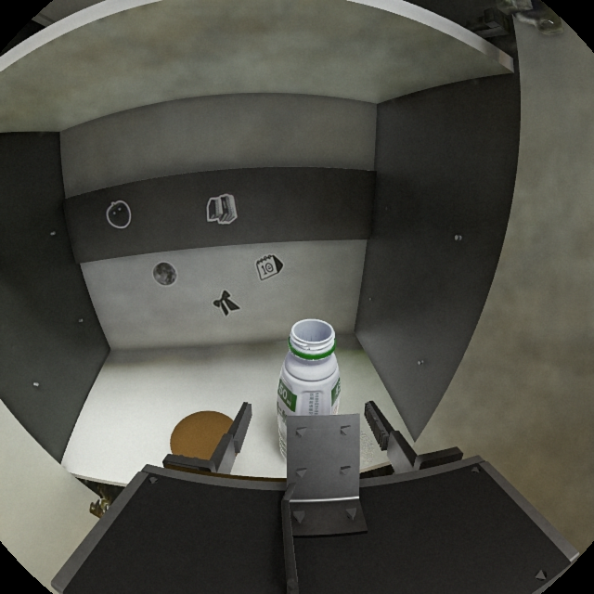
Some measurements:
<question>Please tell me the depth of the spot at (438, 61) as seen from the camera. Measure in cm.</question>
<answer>Approximately 13.0 cm.</answer>
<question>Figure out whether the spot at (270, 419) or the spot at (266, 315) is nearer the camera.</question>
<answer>The spot at (270, 419).</answer>
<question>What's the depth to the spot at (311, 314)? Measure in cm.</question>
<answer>Approximately 48.2 cm.</answer>
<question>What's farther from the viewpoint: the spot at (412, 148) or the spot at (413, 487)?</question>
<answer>The spot at (412, 148).</answer>
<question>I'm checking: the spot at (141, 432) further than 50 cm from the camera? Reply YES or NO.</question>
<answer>NO.</answer>
